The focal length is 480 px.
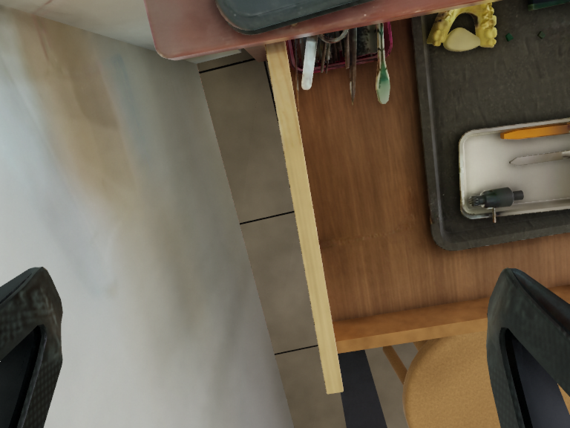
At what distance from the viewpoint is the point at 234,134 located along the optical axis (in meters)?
1.23

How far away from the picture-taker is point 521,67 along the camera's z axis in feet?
1.59

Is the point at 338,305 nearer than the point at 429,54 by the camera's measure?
No

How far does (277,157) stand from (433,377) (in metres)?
0.65

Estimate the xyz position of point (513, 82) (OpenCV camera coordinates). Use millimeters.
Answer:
(232, -133, 488)

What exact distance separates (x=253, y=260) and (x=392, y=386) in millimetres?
559

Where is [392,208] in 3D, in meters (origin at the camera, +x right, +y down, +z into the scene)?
(0.117, -0.006, 0.523)

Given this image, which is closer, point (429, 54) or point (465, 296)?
point (429, 54)

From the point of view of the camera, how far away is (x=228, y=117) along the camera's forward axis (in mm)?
1222

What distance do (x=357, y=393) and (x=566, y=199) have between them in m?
0.32

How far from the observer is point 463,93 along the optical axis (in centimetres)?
49.0

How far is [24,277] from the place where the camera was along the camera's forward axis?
0.10 m

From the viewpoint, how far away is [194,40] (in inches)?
12.80

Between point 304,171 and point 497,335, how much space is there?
0.940 ft

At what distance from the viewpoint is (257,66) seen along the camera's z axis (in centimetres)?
119.1

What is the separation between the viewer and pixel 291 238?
130.0cm
